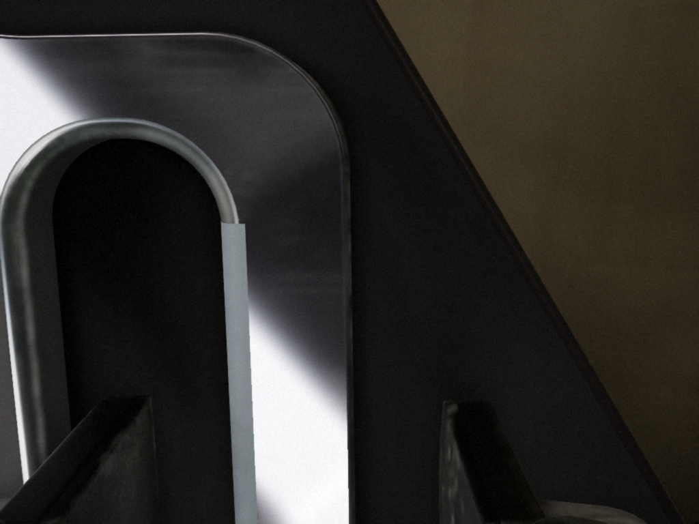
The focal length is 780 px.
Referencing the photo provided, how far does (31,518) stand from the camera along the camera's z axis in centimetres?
7.6

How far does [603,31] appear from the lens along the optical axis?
0.828m

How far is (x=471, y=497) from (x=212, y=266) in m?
0.064

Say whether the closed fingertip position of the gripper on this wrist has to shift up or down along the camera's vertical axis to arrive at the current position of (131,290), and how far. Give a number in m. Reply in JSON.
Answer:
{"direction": "up", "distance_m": 0.024}

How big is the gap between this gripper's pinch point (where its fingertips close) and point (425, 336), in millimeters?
32

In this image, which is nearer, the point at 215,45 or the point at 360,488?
the point at 215,45

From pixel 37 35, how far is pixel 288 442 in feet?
0.220

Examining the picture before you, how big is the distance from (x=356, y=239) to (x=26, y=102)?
5.4 cm

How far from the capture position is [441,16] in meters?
0.827

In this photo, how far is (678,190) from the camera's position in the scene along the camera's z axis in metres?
0.858

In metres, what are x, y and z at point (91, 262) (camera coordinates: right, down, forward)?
(-0.044, 0.000, 0.131)

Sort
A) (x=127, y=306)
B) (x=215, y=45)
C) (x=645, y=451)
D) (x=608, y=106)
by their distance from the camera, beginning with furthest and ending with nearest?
(x=645, y=451)
(x=608, y=106)
(x=127, y=306)
(x=215, y=45)

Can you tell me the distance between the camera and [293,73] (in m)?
0.105

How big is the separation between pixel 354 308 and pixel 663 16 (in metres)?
0.813

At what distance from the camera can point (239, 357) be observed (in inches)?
4.46

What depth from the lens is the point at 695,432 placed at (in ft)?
2.991

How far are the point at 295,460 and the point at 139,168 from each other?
0.054m

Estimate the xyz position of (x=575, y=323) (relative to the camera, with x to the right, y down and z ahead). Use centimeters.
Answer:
(25.8, 7.0, 88.9)

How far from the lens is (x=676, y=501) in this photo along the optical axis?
928mm

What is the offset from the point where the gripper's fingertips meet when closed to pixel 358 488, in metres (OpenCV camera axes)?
(0.009, 0.011, 0.023)

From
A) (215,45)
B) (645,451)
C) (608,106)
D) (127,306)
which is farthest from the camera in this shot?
(645,451)

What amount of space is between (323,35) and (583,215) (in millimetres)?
788

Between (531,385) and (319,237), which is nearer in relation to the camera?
(319,237)

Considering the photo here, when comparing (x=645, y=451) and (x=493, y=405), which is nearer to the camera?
(x=493, y=405)

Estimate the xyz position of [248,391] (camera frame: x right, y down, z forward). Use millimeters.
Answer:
(-15, 19, 114)

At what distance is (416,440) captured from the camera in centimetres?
13.6

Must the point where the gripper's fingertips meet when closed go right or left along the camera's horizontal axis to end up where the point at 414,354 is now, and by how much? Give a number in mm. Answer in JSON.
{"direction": "right", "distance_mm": 19}
